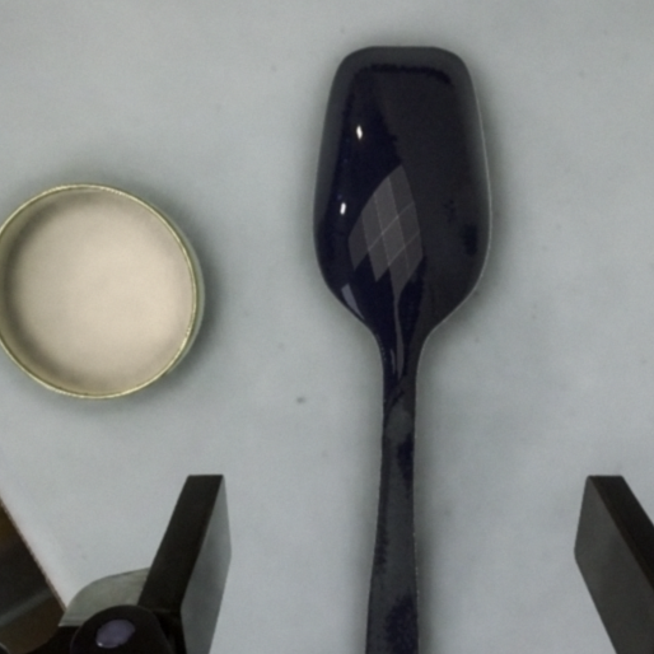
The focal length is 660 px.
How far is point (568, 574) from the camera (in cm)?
22.4
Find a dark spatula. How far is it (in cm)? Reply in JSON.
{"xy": [387, 265], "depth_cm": 18.4}
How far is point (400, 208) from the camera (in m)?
0.18
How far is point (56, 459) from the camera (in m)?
0.22
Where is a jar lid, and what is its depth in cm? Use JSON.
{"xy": [66, 269], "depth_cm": 20.9}
